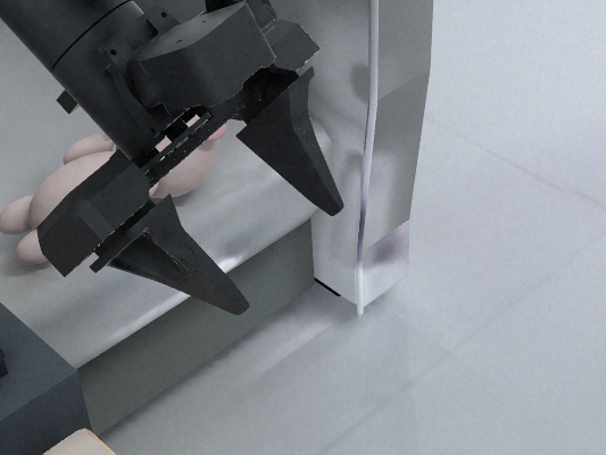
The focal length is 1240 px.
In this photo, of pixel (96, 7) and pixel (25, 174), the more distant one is pixel (25, 174).
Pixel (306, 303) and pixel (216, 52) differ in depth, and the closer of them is pixel (216, 52).
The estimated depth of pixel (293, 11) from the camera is 1.39 meters.
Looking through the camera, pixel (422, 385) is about 1.54 meters away.
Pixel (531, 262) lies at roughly 1.70 meters from the camera.
